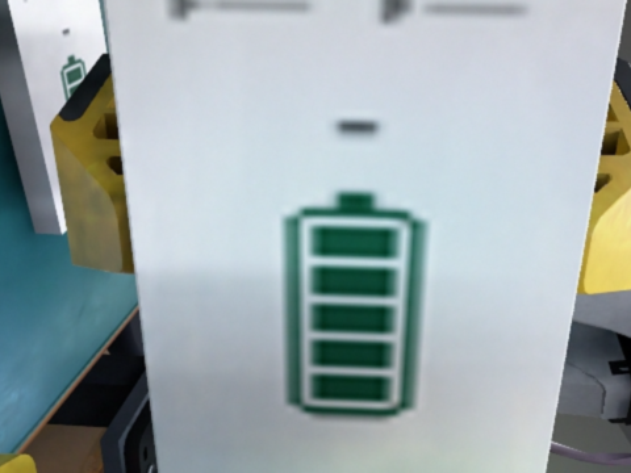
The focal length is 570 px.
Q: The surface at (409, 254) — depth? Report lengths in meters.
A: Close to 0.097 meters.
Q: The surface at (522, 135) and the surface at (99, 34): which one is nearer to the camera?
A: The surface at (522, 135) is closest.
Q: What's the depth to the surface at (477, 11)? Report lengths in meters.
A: 0.083 meters, roughly.
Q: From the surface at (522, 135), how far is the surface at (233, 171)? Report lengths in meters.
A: It comes to 0.047 meters.
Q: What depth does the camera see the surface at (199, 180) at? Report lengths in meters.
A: The surface at (199, 180) sits about 0.096 meters away.
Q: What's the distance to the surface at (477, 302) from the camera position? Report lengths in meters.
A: Roughly 0.099 meters from the viewpoint.
